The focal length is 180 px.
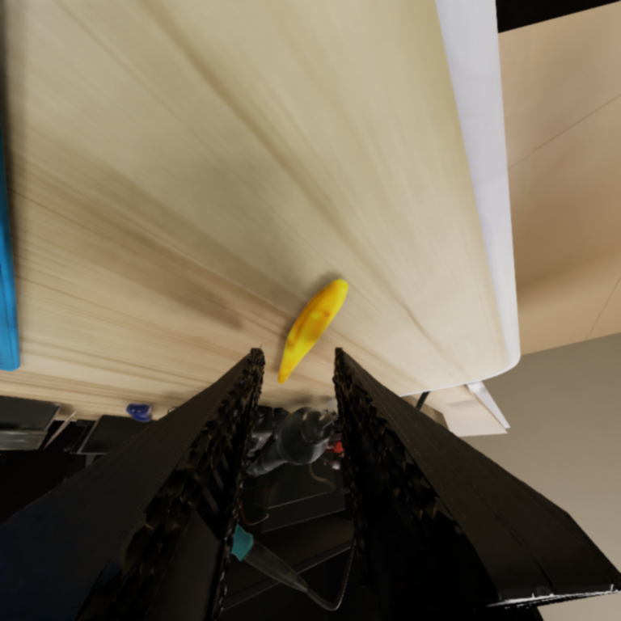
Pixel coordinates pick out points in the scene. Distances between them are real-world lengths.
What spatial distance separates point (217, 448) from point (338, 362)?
0.056 meters

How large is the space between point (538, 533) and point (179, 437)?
6.2 centimetres

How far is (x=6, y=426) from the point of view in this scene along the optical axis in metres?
0.195

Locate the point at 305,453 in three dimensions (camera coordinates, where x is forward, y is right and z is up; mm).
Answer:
(187, -5, -145)

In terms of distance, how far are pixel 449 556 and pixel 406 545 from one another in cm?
1.6

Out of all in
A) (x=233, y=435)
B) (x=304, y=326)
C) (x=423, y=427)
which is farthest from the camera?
(x=304, y=326)

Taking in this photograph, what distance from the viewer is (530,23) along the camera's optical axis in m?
0.212

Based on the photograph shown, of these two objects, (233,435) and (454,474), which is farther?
(233,435)

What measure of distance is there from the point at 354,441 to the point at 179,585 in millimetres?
58

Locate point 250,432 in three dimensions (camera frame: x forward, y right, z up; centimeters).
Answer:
(7.7, -2.5, -5.1)

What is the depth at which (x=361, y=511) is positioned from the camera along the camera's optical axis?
61 millimetres

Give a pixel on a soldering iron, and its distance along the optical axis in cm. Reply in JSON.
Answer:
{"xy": [273, 568], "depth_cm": 20.6}

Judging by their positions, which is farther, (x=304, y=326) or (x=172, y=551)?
(x=304, y=326)

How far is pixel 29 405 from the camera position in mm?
207

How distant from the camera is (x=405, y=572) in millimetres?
39

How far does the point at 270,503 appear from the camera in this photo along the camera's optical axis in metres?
0.455

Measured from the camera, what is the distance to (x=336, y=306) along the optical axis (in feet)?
0.265

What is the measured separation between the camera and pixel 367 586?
57 mm
